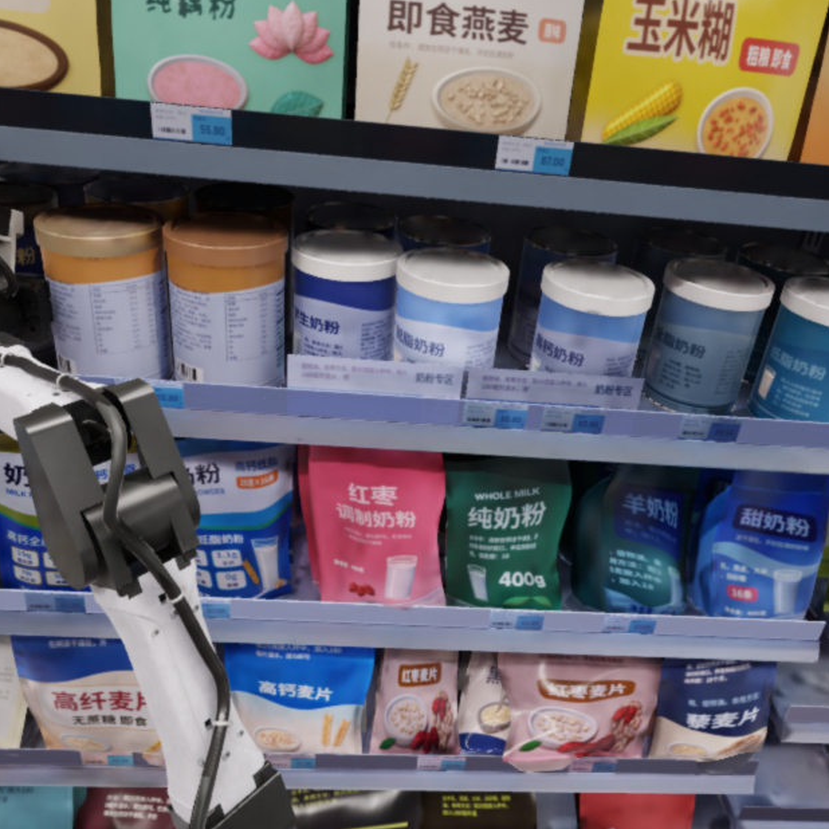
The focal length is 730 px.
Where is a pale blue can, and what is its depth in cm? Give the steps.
Pixel: (604, 297)
Opposite edges: (539, 312), (642, 327)
Apparent span = sqrt((642 - 539)^2 + (327 - 312)^2) = 104 px
Actual span: about 11.9 cm
Depth = focal length * actual span / apparent span = 730 * 11.9 / 104 = 83.5 cm
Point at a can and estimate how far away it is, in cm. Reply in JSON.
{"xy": [105, 332], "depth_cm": 80.0}
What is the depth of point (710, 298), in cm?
86.7
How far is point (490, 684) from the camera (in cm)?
122.3
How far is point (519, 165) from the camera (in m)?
0.727
